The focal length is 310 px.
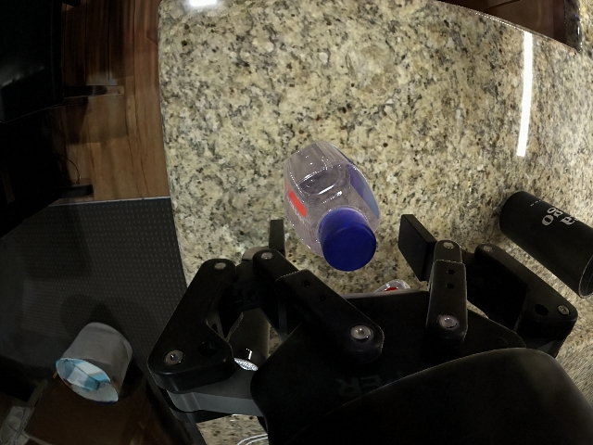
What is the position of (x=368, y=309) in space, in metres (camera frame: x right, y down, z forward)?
(0.023, 0.027, 0.092)

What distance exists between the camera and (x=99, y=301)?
58.51 inches

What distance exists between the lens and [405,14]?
0.261 metres

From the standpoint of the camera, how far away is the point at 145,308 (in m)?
1.507

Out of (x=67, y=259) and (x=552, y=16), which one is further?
(x=67, y=259)

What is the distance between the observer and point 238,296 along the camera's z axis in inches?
4.59

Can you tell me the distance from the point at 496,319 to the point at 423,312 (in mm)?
50

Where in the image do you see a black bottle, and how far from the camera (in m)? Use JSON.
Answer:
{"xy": [558, 243], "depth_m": 0.247}

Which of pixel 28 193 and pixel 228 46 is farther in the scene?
pixel 28 193

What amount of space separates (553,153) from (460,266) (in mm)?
406

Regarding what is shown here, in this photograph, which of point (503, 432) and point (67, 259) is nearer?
point (503, 432)

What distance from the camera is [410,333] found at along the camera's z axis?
0.081 metres

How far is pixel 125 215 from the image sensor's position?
1.295m

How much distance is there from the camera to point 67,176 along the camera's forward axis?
3.901 ft

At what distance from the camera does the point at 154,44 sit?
1.014 meters

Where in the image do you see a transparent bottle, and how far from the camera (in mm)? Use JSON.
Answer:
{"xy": [324, 188], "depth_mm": 190}

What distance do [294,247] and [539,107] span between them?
1.263 feet

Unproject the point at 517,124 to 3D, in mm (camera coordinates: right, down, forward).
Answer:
(287, -127, 311)

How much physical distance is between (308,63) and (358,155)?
112 mm
